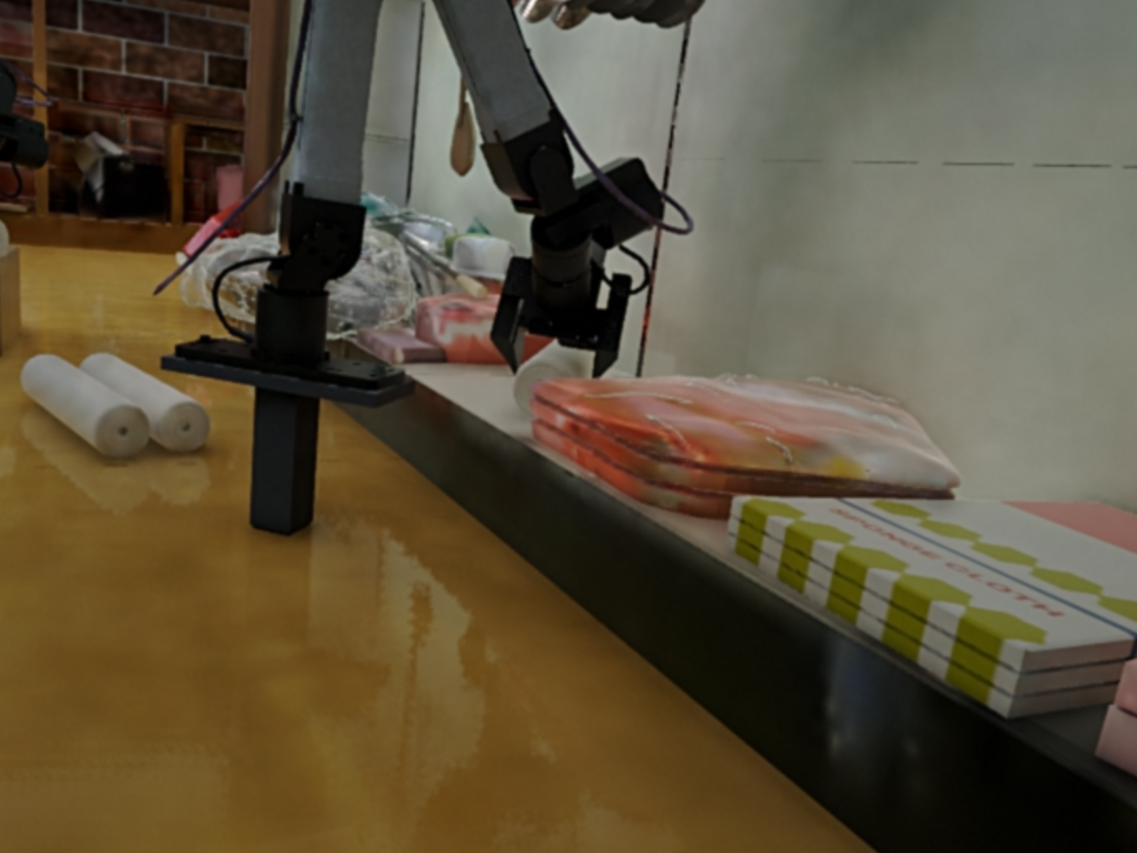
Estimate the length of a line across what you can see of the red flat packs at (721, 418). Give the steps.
Actual size ≈ 30.3 cm
Endpoints: (551, 402), (928, 439)
Size in the image = √((928 - 551)² + (439 - 402)²) = 379 px
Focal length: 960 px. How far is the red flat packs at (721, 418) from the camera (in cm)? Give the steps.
Distance from the camera = focal length · actual size / size in the image = 960 · 30.3 / 379 = 76.7 cm
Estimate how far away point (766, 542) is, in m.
0.600
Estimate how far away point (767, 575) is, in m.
0.597
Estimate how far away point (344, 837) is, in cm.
47.6
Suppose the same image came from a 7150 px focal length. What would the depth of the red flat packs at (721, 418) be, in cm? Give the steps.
Distance from the camera = focal length · actual size / size in the image = 7150 · 30.3 / 379 = 571.6 cm
